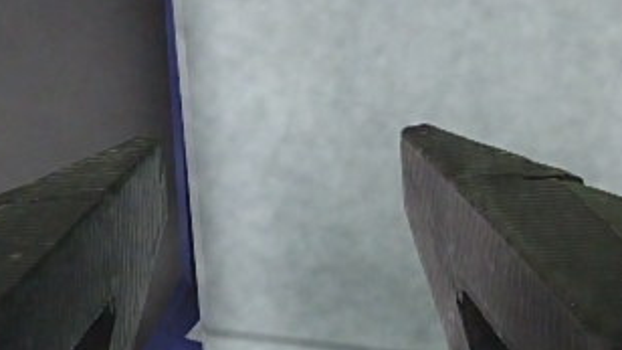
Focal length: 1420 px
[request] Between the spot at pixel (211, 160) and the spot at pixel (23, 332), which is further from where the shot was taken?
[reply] spot at pixel (211, 160)
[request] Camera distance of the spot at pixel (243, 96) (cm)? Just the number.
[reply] 21.1
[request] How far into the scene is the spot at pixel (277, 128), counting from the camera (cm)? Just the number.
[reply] 21.4
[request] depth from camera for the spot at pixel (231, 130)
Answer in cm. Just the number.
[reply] 21.3
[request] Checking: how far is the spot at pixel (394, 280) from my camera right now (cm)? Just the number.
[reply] 22.7
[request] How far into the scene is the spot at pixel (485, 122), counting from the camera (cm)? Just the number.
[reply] 21.8
